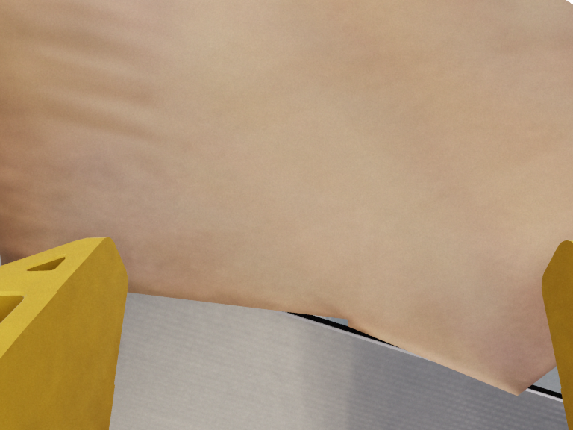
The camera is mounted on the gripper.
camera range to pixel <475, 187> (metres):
0.125
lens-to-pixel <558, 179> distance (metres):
0.121
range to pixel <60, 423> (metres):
0.072
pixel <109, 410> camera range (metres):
0.090
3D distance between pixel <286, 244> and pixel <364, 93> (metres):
0.050
